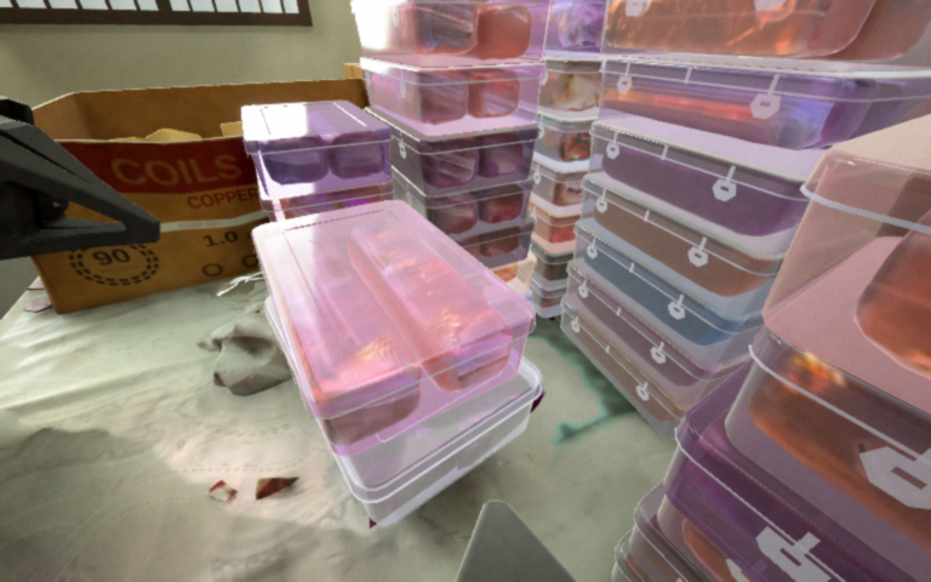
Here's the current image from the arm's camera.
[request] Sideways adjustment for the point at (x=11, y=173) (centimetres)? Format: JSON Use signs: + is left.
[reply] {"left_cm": 23.2}
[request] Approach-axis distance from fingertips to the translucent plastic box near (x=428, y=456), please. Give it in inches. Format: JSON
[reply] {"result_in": 2.9}
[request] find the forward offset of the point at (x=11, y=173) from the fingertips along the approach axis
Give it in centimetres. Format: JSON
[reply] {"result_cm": 12.7}
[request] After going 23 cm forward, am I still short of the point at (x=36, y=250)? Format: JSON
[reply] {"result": false}
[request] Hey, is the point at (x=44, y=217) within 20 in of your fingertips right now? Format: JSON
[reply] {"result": true}
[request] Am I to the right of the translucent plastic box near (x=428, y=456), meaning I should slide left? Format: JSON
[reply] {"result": true}
